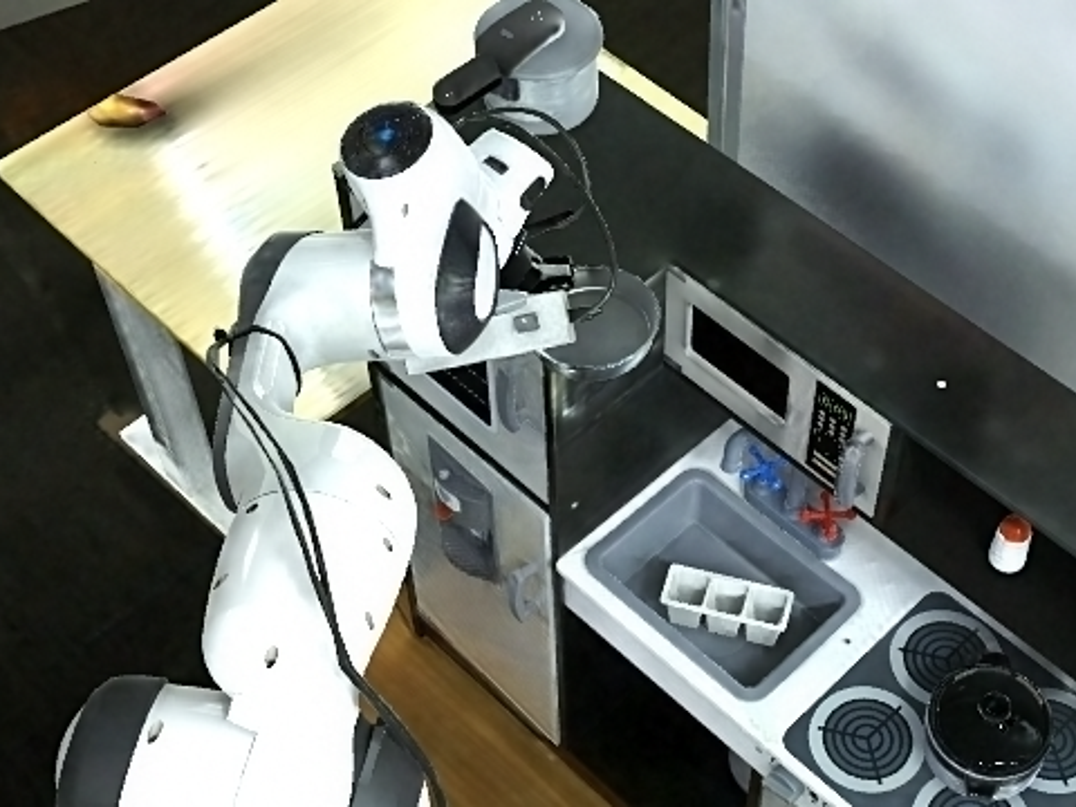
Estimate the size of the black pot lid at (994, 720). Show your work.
Actual size: about 12.1 cm
Opposite edges: (928, 720), (1053, 720)
Size in pixels = 1053 - 928 = 125 px
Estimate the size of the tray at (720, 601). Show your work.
Actual size: about 13.7 cm
Opposite edges: (663, 590), (788, 620)
Size in pixels = sqrt((788 - 663)^2 + (620 - 590)^2) = 129 px
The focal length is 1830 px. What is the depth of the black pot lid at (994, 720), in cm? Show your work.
Distance = focal length * actual size / size in pixels = 1830 * 12.1 / 125 = 177.1 cm
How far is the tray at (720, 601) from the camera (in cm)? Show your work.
Distance = focal length * actual size / size in pixels = 1830 * 13.7 / 129 = 194.3 cm
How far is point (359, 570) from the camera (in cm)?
107.7
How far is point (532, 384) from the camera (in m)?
1.757
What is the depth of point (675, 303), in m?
1.779
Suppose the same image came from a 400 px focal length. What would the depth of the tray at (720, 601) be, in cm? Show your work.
Distance = focal length * actual size / size in pixels = 400 * 13.7 / 129 = 42.5 cm
